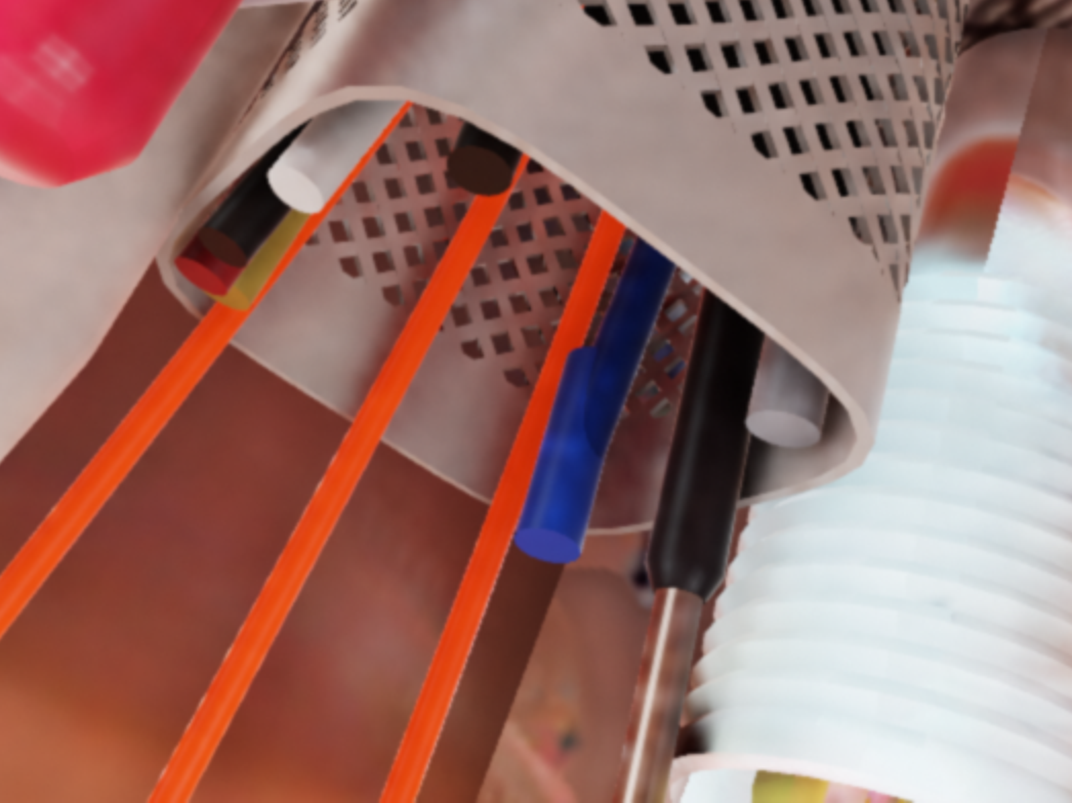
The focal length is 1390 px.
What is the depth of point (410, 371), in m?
0.24
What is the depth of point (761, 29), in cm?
18.9
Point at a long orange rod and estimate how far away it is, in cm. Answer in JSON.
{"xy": [31, 566], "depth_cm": 20.0}
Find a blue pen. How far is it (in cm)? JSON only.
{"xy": [638, 296], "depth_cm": 24.4}
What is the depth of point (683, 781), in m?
0.22
